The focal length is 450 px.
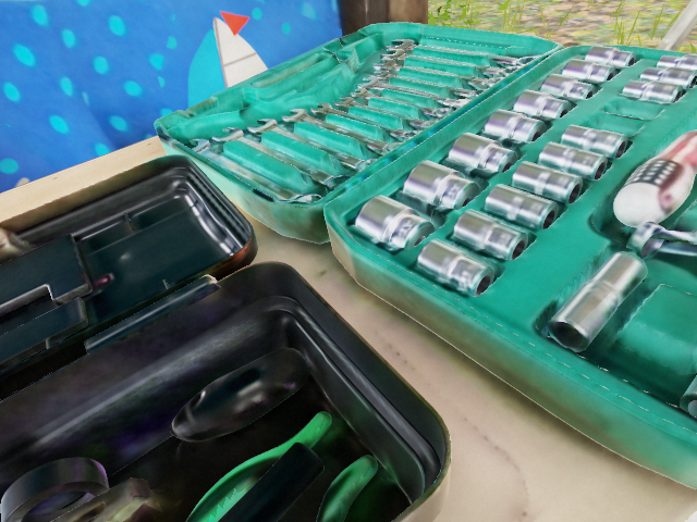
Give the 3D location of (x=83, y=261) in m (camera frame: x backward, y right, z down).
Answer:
(-0.292, -0.171, 0.000)

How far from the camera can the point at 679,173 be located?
10.53 inches

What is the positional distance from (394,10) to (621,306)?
0.550 metres

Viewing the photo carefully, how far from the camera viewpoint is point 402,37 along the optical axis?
63.0cm

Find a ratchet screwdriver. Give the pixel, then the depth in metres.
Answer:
(652, 194), 0.259 metres

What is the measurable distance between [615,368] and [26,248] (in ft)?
1.173

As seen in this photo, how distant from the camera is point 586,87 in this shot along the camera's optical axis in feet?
1.278

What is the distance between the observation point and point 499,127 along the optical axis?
0.366 m

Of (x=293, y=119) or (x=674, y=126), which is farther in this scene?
(x=293, y=119)

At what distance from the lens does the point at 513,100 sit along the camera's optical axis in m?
0.406

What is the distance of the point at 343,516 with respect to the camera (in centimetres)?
18.2

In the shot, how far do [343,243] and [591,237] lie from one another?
0.485 feet

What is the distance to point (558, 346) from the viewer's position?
0.215 meters

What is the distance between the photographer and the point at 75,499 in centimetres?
21.9

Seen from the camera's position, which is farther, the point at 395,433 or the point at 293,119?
the point at 293,119

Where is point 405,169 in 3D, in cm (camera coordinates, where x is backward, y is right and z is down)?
(-35.2, 4.5, -7.2)

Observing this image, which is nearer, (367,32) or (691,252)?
(691,252)
